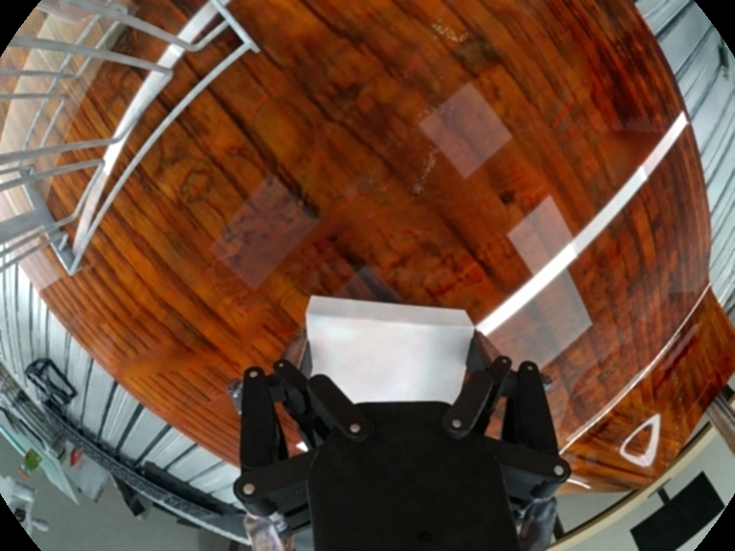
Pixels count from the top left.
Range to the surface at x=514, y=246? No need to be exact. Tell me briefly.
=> Looks like 7 inches.
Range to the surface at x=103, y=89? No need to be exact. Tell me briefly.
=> Looks like 5 inches.
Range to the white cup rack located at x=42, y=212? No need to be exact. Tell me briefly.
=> Looks like 6 inches.
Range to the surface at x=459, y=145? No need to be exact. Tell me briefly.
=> Looks like 6 inches.
